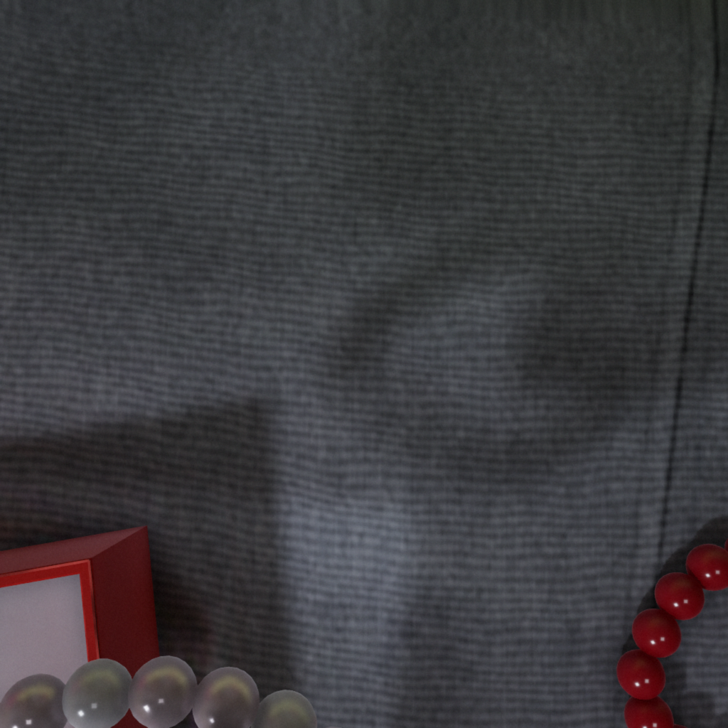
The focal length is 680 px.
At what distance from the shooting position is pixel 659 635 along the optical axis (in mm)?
139

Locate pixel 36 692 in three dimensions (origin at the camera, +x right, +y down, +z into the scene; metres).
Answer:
(-0.034, 0.034, 0.071)

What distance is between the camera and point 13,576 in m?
0.114

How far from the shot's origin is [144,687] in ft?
0.233

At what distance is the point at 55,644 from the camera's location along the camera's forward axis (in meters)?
0.143

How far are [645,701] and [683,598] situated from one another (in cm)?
2.3

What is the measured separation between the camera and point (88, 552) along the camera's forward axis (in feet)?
0.397

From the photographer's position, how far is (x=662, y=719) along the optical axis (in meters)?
0.138

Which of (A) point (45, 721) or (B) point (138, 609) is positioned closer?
(A) point (45, 721)

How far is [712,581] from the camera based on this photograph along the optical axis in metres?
0.141

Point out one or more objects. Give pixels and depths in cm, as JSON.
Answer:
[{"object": "red bead bracelet", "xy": [672, 598], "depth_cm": 14.0}]

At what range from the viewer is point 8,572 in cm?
11.4

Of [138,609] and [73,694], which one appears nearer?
[73,694]

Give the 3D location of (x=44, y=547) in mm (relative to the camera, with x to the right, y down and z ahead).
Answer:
(-65, 37, 139)

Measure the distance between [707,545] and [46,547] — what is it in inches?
5.38

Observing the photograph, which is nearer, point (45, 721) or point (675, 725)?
point (45, 721)

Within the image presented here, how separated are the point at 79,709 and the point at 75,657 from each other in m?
0.083
